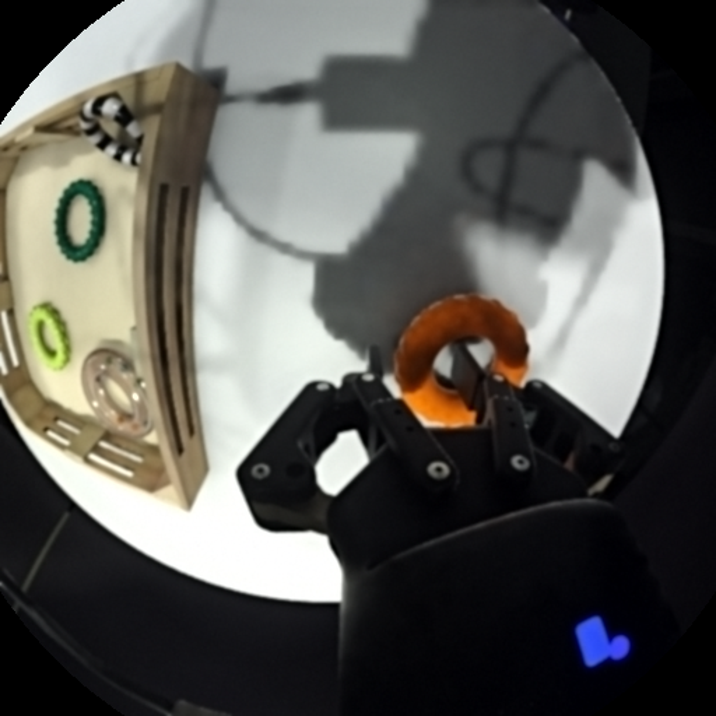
the light green ring located at [53, 320]–pixel [281, 132] distance: 9.5 inches
the orange ring located at [409, 372] observed depth: 6.5 inches
Euclidean distance the orange ring located at [409, 372] to the dark green ring located at [60, 231]: 10.8 inches
the dark green ring located at [60, 231] depth estimate: 4.9 inches
nearer of pixel [320, 428] and the light green ring located at [53, 320]: pixel [320, 428]
pixel [105, 543] camera range: 28.3 inches
Euclidean pixel [520, 259]–the clear ring located at [132, 389]: 10.9 inches
the clear ring located at [132, 389] camera distance: 6.7 inches
